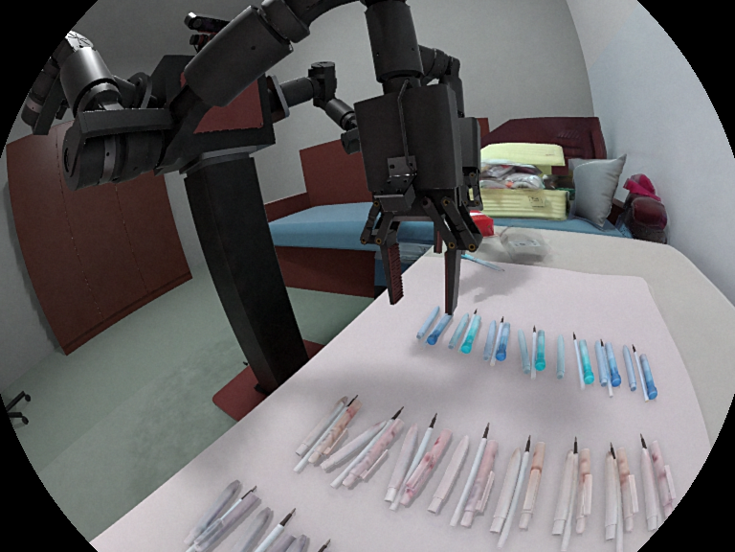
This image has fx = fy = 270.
Q: Using depth, how far is the pen refill seen at [511, 513] from point [444, 325]? I need it in m. Just the number.
A: 0.264
Q: what is distance of the pen refill seen at [511, 513] to the camera
I need it in m. Just the number.
A: 0.122
Q: In terms of distance from the camera, does point [300, 393] exceed point [405, 330]?
A: no
Q: How far into the scene is point [444, 325], counting from the camera? I need it in m. Just the number.
A: 0.363
Q: Are the camera and point [338, 269] separated by more than 0.7 m?
A: yes
